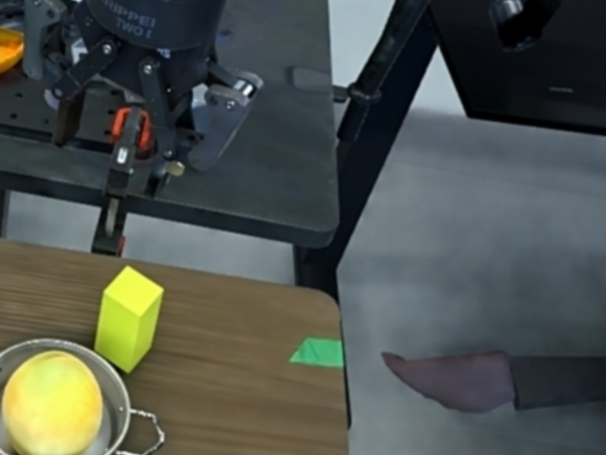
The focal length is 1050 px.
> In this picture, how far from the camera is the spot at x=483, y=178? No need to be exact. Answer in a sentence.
The distance between the lens and the spot at x=483, y=178 is 2.1 m.
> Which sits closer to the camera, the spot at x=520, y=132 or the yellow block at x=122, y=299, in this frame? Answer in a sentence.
Of the spot at x=520, y=132 and the yellow block at x=122, y=299, the lower depth value goes to the yellow block at x=122, y=299.
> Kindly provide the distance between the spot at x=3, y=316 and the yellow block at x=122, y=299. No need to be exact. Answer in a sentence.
The real-world distance between the spot at x=3, y=316 and the yellow block at x=122, y=299 is approximately 0.1 m.
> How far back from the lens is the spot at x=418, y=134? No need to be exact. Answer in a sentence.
The range from the camera to the spot at x=418, y=134 is 2.2 m.
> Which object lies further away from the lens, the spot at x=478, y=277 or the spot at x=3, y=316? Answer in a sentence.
Depth comparison of the spot at x=478, y=277 and the spot at x=3, y=316: the farther is the spot at x=478, y=277.
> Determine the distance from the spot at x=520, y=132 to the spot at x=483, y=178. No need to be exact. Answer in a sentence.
The 3D distance between the spot at x=520, y=132 and the spot at x=483, y=178 comes to 0.2 m.
